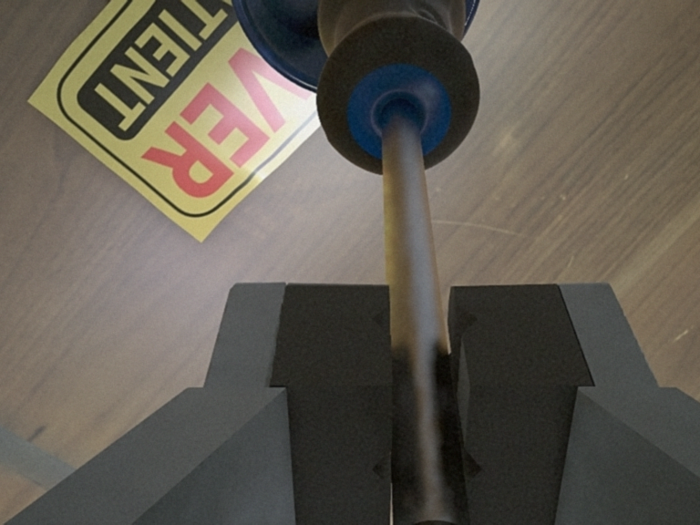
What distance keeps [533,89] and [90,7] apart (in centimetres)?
20.2

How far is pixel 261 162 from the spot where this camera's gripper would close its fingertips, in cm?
31.0

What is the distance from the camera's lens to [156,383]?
0.423 m

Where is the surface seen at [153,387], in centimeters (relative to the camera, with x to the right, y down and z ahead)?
(-10.1, 6.4, 42.4)

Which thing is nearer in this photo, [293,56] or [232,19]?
[293,56]

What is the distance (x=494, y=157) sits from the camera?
399 millimetres

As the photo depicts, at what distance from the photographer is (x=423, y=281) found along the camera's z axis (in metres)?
0.088

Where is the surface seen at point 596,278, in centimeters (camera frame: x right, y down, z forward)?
(13.1, 0.8, 43.2)

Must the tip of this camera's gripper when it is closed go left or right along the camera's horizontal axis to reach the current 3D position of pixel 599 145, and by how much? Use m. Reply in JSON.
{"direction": "right", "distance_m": 0.117}

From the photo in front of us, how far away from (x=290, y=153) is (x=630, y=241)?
0.603ft

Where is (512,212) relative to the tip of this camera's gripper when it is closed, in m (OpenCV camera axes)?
(0.075, -0.032, 0.329)

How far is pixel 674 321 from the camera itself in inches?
17.67

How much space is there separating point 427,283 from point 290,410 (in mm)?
29

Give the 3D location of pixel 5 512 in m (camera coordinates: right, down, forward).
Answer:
(-0.182, 0.133, 0.441)

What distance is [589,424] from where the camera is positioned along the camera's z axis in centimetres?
6.1

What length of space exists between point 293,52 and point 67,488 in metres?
0.261

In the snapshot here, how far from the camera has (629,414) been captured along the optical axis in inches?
2.31

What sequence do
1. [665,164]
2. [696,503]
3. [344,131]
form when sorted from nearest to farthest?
[696,503]
[344,131]
[665,164]

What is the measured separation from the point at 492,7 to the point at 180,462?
0.350 metres

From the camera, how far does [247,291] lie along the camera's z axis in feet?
0.242

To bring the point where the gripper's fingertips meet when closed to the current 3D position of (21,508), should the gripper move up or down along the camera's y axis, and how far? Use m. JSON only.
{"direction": "down", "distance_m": 0.123}

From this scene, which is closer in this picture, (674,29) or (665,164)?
(674,29)

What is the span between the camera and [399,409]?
72mm

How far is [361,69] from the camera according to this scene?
13.3 centimetres

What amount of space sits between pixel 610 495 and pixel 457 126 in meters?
0.087

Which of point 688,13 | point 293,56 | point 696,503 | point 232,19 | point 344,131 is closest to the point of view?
point 696,503

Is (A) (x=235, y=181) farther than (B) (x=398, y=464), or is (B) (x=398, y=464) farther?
(A) (x=235, y=181)
